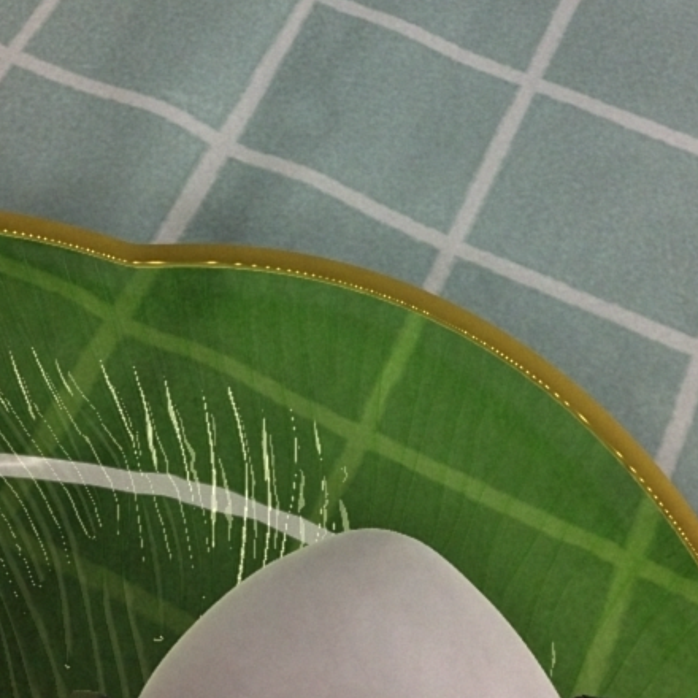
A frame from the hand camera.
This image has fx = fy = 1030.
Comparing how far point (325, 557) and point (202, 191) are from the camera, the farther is point (202, 191).
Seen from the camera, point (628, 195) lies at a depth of 19.2 centimetres.
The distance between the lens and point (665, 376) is 18.0 centimetres.
